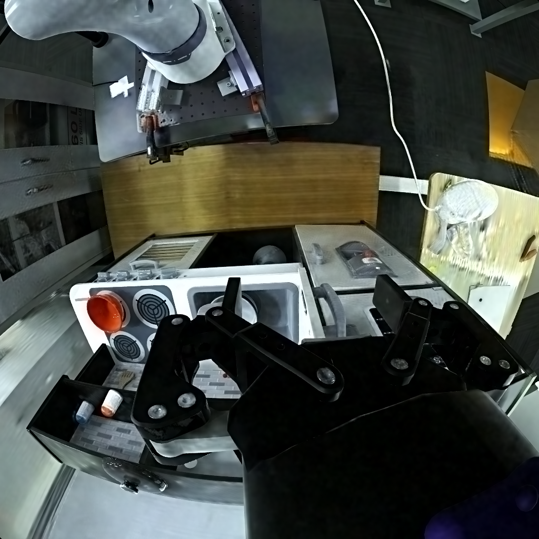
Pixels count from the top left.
Q1. Needed: the hand-frame displacement taking the fingertips to the microwave door near (337, 313). (Unit: centimetres)
A1. right by 4.4, down by 6.0 and forward by 5.1

Q2. What left/right and up/down correction puts pixel (317, 333) dead ahead of the jaws? (Unit: centimetres)
A2. right by 1.4 and down by 5.2

Q3. Are the gripper fingertips closer than 20 cm to pixel (141, 28)? Yes or no?
A3. no

Q4. Distance from the jaw tips to pixel (140, 32) along the approach axis? (Unit: centimetres)
A4. 16.4

Q5. Pixel (140, 32) sits on which side of the fingers, left or right?
A5. left

Q6. From the tips of the fingers, how far forward along the approach axis is pixel (317, 333)? (Unit: centimetres)
A6. 1.0

